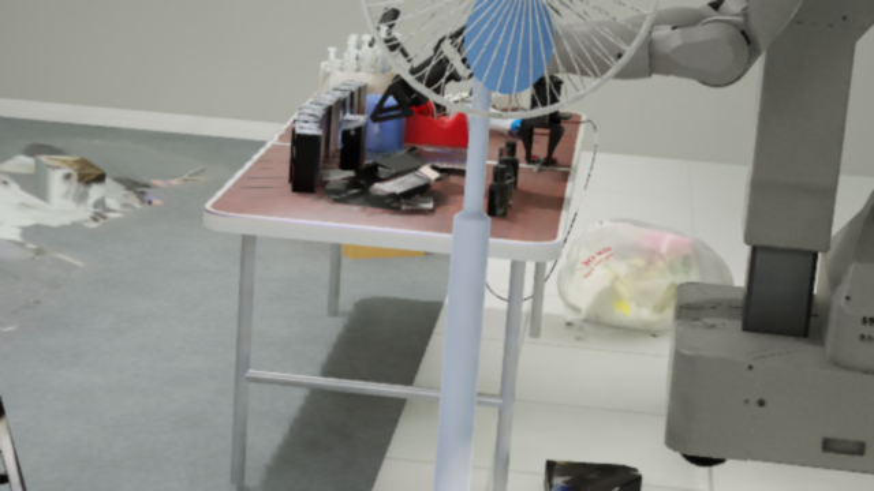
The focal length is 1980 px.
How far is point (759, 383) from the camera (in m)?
3.514
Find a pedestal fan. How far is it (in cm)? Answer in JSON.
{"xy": [497, 52], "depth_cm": 265.6}
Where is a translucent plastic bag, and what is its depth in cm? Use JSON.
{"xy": [604, 277], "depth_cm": 451.4}
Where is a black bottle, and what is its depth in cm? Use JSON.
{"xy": [500, 198], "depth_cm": 333.5}
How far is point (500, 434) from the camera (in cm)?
335.0
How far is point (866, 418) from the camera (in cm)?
350.5
